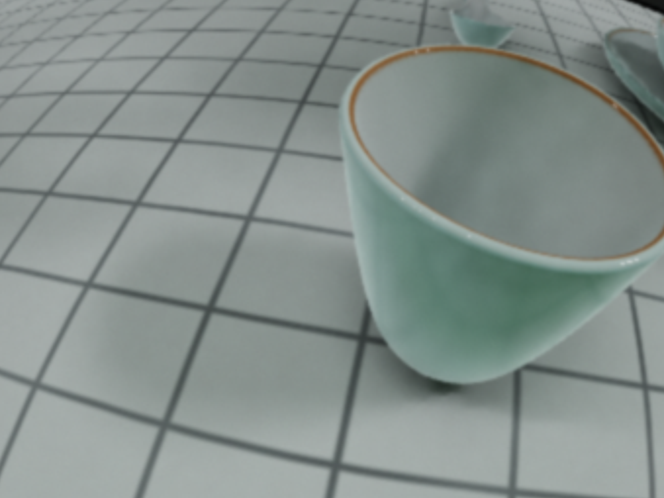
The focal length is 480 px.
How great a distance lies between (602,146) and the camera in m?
0.104

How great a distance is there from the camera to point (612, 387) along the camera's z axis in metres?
0.129

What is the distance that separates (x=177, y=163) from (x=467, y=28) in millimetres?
167

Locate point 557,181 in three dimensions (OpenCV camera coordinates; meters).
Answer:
(0.060, -0.019, 0.118)

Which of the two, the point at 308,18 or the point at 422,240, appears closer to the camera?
the point at 422,240

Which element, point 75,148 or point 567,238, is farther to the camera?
point 75,148

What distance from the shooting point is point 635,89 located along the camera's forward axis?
0.758 feet

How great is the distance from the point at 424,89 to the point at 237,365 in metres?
0.090

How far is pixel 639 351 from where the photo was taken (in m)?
0.137

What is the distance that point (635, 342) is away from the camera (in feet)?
0.458

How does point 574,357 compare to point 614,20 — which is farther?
point 614,20

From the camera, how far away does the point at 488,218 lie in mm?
137

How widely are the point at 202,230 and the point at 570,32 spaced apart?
0.316m

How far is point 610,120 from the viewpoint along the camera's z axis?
0.100 metres

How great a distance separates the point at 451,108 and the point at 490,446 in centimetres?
9.1

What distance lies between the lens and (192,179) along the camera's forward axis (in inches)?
7.24

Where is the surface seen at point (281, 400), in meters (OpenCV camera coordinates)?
(-0.014, 0.041, 0.126)
